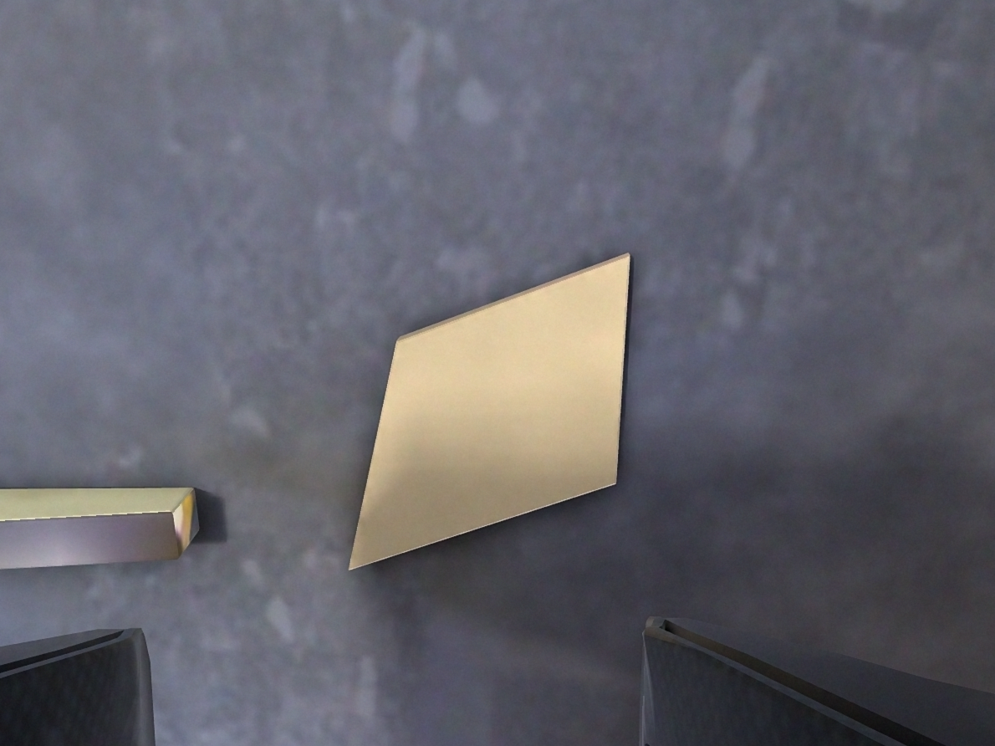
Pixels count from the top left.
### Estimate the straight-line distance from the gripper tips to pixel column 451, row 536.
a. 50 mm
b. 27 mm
a

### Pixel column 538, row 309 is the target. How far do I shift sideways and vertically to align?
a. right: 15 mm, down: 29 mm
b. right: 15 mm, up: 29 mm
b

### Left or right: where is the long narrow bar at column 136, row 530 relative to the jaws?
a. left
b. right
a

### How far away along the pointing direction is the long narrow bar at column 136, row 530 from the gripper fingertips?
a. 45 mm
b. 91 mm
a

